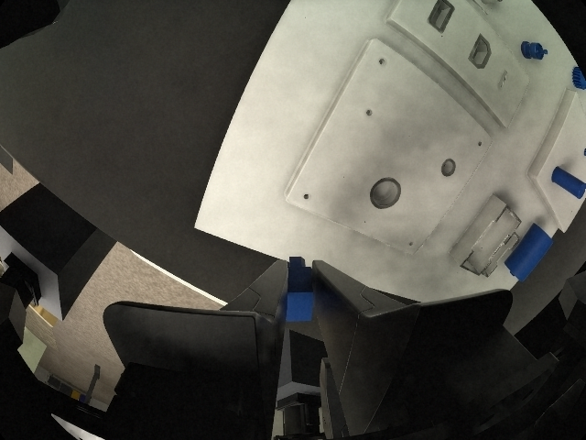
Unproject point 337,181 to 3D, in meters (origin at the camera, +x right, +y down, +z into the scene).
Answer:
(0.026, -0.023, 0.145)

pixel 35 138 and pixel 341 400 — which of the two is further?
pixel 35 138

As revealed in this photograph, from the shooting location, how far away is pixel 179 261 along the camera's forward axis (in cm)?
19.1

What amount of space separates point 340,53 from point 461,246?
178 mm

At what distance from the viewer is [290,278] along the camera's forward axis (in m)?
0.110

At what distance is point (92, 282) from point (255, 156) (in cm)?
178.1

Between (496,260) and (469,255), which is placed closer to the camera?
(469,255)

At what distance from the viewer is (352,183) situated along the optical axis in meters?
0.146

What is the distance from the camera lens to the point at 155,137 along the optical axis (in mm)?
138

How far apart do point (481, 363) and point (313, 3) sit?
15.8cm

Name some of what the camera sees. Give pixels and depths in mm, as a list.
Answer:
- large blue cylinder (528,252): 175 mm

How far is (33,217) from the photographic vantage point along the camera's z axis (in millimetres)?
212

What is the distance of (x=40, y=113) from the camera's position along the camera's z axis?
0.112 m

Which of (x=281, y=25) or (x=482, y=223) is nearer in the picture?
(x=281, y=25)

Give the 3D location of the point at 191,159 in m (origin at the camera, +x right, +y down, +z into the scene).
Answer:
(-0.065, -0.039, 0.148)

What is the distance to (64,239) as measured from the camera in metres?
0.238

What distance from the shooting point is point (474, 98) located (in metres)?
0.124

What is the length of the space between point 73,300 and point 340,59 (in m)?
0.483
